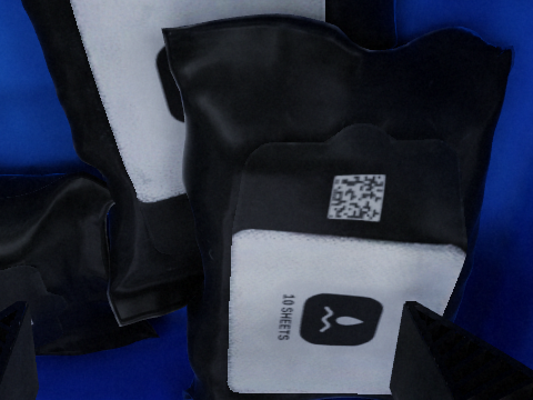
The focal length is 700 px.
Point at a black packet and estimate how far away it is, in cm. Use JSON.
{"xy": [372, 188], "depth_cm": 15.9}
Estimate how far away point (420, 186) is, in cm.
16.2
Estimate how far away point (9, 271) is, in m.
0.198
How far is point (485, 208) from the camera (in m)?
0.209
